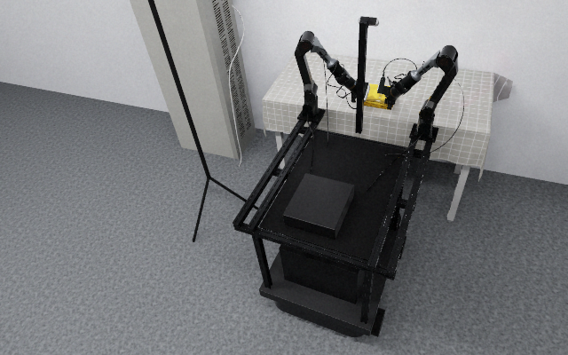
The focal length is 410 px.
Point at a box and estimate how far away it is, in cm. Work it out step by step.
Pixel: (329, 204)
Edge pixels: (292, 197), (345, 212)
Span in pixels = sqrt((345 - 292)^2 + (212 - 197)^2) = 55 px
True span ≈ 23.7 cm
Depth = focal length * true span / span in pixels = 410 * 23.7 / 55 = 176.7 cm
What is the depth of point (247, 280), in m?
2.405
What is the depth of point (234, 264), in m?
2.491
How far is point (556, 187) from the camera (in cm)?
266.0
